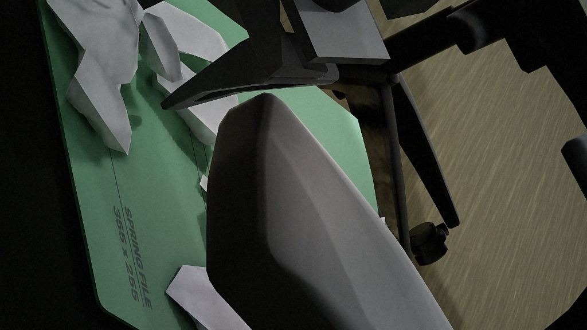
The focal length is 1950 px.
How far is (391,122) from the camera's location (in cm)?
278.9

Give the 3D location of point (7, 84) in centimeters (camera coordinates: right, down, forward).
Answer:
(-12.0, -3.4, 81.9)

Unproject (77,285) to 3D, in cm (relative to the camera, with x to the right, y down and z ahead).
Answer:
(-8.8, 4.9, 79.5)

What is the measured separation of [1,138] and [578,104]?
1844 millimetres

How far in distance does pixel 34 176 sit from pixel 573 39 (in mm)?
1800

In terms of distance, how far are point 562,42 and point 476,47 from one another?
0.161 meters

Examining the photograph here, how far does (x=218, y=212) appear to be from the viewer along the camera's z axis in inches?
23.33

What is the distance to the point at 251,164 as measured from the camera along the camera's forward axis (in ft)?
1.973

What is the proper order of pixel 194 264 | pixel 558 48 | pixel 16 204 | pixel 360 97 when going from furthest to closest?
pixel 360 97 → pixel 558 48 → pixel 194 264 → pixel 16 204

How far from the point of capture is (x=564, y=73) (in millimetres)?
2548

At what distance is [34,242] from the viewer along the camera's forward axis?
77.7 centimetres

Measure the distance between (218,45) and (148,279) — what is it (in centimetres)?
19.6

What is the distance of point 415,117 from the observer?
9.531ft

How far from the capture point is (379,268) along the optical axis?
64.2 centimetres

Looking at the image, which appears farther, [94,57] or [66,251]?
[94,57]

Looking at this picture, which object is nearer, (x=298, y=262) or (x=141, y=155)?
(x=298, y=262)

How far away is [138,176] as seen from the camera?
2.907ft
